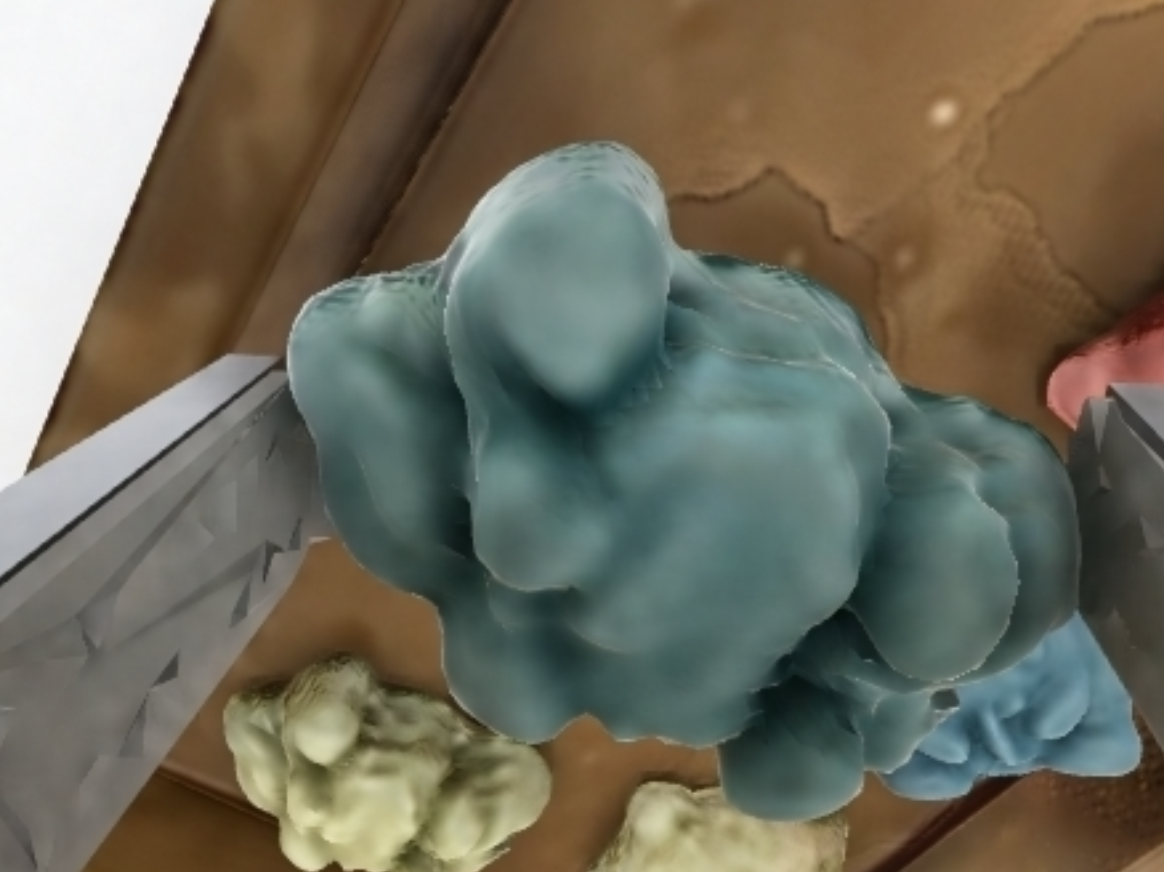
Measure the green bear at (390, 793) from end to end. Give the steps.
True span ≈ 5.8 cm
Edge pixels: (225, 708), (504, 852)
Apparent span = sqrt((504 - 225)^2 + (852 - 708)^2) = 314 px
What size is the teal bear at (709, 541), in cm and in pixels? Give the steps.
True span ≈ 5.6 cm
Edge pixels: (335, 284), (953, 709)
Apparent span = sqrt((953 - 335)^2 + (709 - 284)^2) = 750 px
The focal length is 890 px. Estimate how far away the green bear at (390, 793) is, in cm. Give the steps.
Depth = focal length * true span / apparent span = 890 * 5.8 / 314 = 16.4 cm
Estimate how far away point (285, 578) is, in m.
0.07
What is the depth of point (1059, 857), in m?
0.17
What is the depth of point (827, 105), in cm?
11.7
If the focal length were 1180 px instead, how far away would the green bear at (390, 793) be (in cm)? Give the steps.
Depth = focal length * true span / apparent span = 1180 * 5.8 / 314 = 21.8 cm
